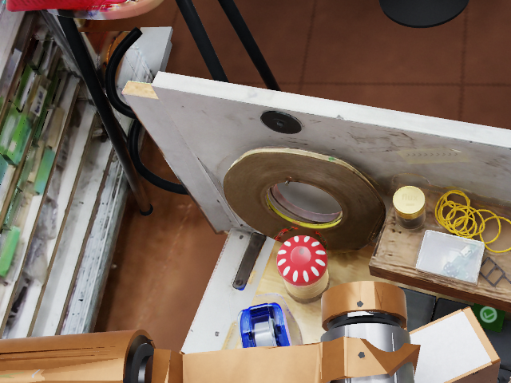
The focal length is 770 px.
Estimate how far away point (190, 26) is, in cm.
134.7
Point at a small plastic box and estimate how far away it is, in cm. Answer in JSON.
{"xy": [436, 250], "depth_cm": 66.6}
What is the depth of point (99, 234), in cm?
179.1
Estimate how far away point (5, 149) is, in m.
1.488
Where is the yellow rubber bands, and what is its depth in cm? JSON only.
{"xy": [456, 191], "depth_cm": 69.5}
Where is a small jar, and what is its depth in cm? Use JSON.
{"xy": [421, 219], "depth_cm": 67.8}
